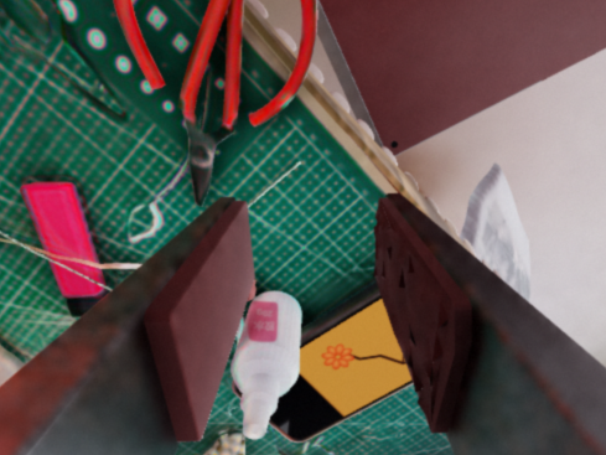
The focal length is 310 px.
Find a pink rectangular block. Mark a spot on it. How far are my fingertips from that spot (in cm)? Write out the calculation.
Where the fingertips would meet: pixel (311, 239), depth ~ 7.7 cm
Pink rectangular block: pixel (57, 200), depth ~ 15.8 cm
Forward = object depth - fingertip depth = 15.8 - 7.7 = 8.1 cm
Right of the fingertips ~ -13.2 cm
Down from the fingertips ~ -1.6 cm
Distance = sqrt(forward**2 + right**2 + down**2) = sqrt(8.1**2 + (-13.2)**2 + (-1.6)**2) = 15.6 cm
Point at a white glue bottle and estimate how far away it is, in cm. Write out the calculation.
Position in the image: (269, 335)
Opposite edges: (235, 351), (299, 354)
Size in the image = sqrt((299 - 235)**2 + (354 - 351)**2) = 64 px
True size ~ 3.1 cm
Depth = focal length * true size / size in the image = 310 * 3.1 / 64 = 15.0 cm
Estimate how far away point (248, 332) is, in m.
0.158
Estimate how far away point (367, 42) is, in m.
0.513
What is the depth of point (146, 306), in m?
0.034
